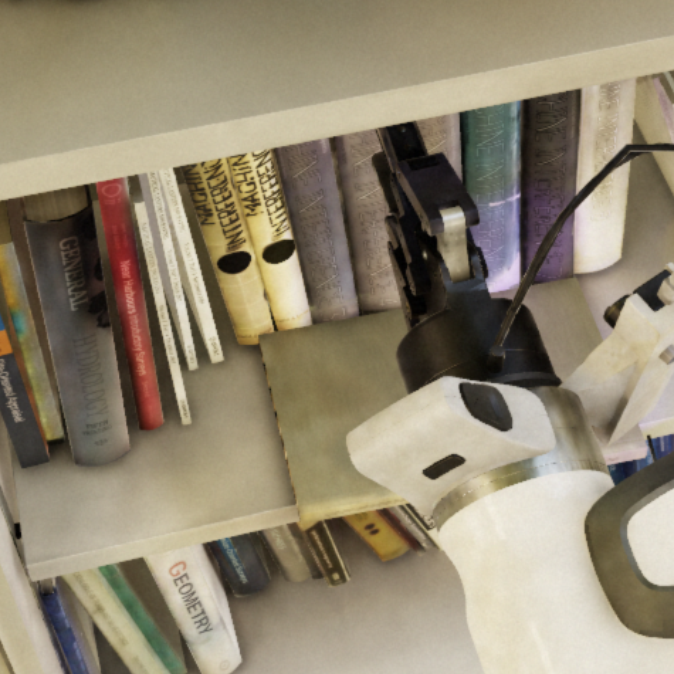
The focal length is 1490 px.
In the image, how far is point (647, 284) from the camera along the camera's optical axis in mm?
709

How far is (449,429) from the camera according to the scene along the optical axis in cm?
67.7

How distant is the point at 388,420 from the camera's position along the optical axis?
2.252ft

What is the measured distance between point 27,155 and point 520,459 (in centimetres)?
27.1

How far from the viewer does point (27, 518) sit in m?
1.017

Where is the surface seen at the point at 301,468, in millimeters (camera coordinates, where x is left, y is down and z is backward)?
(25, 89, -1024)

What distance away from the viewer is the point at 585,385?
2.432ft

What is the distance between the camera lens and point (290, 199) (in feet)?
3.209

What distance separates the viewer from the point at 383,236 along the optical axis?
3.396 feet

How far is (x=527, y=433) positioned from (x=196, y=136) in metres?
0.210

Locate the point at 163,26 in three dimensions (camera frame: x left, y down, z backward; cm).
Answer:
(8.8, -15.9, -74.9)

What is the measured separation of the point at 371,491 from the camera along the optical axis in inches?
40.01
